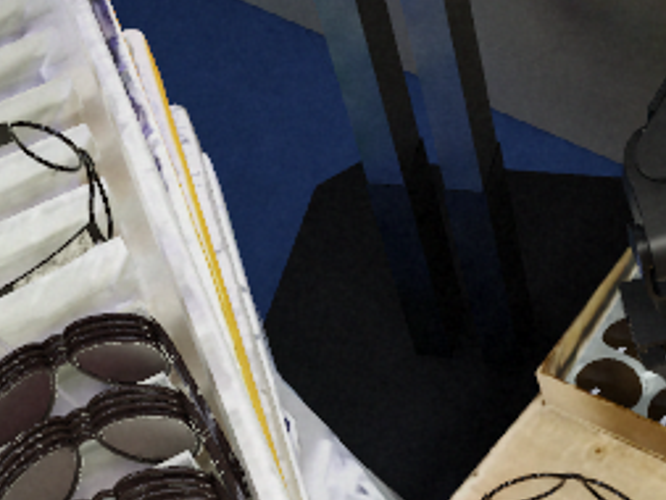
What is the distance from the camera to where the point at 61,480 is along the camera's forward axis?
881 mm

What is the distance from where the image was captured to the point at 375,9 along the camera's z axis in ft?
5.03

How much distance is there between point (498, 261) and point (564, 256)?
29.4 cm

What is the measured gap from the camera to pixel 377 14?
154.2 centimetres

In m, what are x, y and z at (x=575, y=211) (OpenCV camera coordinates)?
(0.341, -0.055, 2.065)

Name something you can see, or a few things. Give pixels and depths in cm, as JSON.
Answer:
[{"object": "sunglasses", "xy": [11, 414], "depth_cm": 91.1}]

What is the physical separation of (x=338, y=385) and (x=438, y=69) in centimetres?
58.9

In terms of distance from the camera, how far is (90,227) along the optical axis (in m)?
0.96

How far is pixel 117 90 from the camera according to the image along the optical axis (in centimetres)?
105.5

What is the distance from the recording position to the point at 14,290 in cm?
95.1

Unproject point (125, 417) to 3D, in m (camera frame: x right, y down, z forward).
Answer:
(-0.125, 0.100, 0.860)

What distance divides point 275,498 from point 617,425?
0.51 metres

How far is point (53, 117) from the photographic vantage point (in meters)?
1.12

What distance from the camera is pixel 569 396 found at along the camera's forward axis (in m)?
1.25
